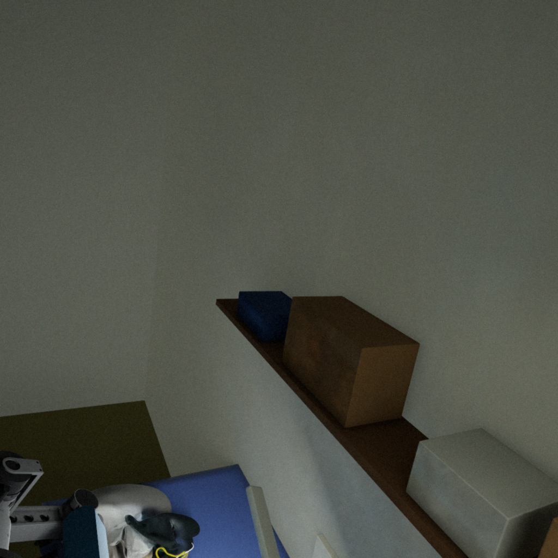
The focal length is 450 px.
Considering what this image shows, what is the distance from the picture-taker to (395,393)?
2.756 ft

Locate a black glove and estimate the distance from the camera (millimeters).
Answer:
(162, 528), 1208 millimeters

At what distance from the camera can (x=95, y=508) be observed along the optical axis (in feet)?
3.449

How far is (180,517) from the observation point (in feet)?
4.113

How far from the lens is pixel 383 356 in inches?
31.29

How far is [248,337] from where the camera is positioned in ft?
3.788

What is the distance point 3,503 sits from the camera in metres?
0.832

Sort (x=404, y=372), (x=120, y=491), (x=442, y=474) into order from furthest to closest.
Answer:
1. (x=120, y=491)
2. (x=404, y=372)
3. (x=442, y=474)

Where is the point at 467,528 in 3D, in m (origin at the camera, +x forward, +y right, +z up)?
(0.574, 0.241, -0.320)

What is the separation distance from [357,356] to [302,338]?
19.0 centimetres

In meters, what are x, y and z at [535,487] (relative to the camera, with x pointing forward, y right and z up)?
(0.588, 0.337, -0.274)

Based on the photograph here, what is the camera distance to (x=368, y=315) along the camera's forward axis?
940 mm

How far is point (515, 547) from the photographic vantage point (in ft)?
1.821

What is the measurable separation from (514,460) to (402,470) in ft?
0.549

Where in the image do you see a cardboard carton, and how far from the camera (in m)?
[349, 374], 0.798 m

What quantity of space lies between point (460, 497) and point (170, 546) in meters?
0.886

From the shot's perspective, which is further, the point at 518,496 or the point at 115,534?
the point at 115,534

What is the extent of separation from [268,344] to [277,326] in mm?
51
